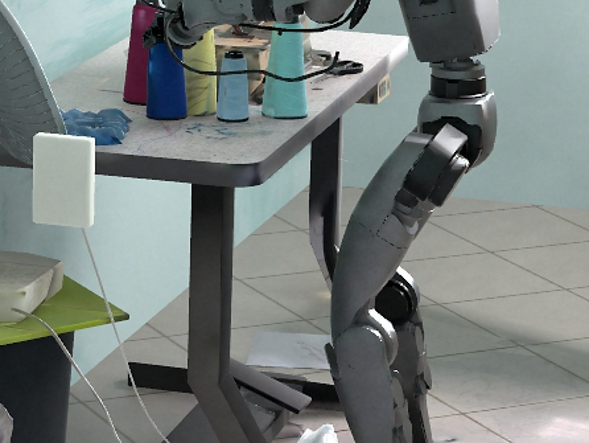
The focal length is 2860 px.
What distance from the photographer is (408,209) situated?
14.565 feet

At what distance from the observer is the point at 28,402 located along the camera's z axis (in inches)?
162.47

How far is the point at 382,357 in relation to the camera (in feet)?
14.738

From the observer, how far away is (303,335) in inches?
226.67

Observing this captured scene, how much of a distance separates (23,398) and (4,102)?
442mm

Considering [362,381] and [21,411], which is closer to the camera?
[21,411]

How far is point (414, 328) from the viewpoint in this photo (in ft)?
15.710

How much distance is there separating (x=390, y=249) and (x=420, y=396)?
443 mm

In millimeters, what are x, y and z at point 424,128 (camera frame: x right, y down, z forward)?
(204, -145, 4491)

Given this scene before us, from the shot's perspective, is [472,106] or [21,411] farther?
[472,106]

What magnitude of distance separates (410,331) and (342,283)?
1.082 feet

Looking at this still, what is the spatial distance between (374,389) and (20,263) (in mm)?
633

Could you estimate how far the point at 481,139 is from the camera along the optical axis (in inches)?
176.32

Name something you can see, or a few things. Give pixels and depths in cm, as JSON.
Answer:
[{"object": "lime-green flat board", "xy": [12, 332], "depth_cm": 405.1}]

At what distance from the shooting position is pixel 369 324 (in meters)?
4.506

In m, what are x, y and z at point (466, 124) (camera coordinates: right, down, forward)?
(0.269, -0.151, 4.471)

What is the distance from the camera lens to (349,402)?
4520mm

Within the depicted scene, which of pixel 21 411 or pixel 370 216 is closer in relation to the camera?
pixel 21 411
